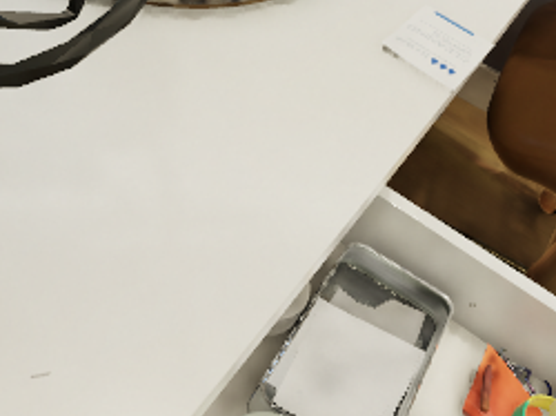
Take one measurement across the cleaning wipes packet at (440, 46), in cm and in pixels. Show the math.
Real size ≈ 5.4 cm
Edge pixels: (405, 22), (473, 68)
Size in the image = √((473 − 405)² + (68 − 22)²) = 82 px
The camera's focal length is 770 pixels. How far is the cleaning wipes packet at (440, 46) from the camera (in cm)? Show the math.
Distance = focal length × real size ÷ size in the image = 770 × 5.4 ÷ 82 = 50.7 cm
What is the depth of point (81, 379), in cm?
29.0
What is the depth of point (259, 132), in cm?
41.1
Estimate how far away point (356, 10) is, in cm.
52.2
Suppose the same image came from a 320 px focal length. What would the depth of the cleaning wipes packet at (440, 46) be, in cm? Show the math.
Distance = focal length × real size ÷ size in the image = 320 × 5.4 ÷ 82 = 21.1 cm
